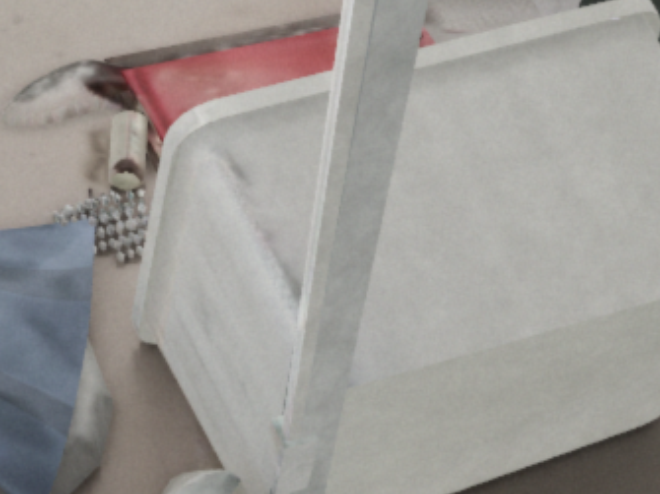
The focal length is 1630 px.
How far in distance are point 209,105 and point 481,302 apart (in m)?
0.371

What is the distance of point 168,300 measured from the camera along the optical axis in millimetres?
2058

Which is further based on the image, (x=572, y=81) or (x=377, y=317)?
(x=572, y=81)

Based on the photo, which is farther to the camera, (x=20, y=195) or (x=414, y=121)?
(x=20, y=195)

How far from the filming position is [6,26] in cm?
255.5

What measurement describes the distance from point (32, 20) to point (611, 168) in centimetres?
107.2

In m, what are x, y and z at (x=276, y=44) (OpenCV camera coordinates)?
(-0.083, -0.316, 2.546)

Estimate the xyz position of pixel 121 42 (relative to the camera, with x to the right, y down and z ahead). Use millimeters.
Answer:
(-329, -323, 2565)

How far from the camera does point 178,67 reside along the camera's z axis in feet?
8.154

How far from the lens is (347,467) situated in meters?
1.875

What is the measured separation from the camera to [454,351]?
1.738 metres

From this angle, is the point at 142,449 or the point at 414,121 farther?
the point at 142,449

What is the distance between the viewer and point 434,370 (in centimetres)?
174.3

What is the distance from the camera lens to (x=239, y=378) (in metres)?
1.903

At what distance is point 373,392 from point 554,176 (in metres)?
0.352

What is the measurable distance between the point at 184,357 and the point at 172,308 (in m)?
0.066

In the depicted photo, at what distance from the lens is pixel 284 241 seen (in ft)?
5.777
